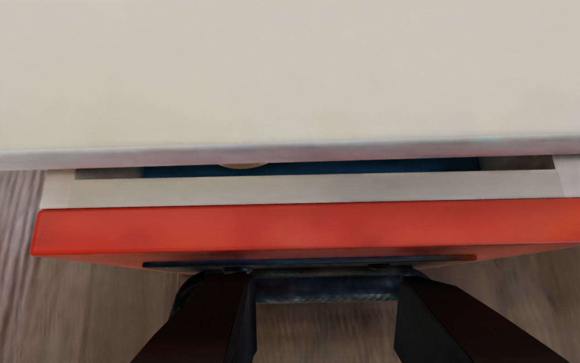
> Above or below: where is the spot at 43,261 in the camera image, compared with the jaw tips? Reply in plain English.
The spot at 43,261 appears above the jaw tips in the camera image.
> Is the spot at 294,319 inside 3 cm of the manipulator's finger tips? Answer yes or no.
No.
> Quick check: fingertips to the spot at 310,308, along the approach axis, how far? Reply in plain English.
4.9 cm forward.
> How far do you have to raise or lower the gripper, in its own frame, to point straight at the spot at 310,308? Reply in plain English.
3.6 cm down.
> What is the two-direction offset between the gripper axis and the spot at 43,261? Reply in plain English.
It's 12.1 cm left and 2.0 cm down.
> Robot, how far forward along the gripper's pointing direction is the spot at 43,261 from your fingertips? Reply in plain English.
Roughly 6.1 cm ahead of the tips.
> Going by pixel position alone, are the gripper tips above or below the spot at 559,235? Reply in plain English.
In the image, the gripper tips are below the spot at 559,235.
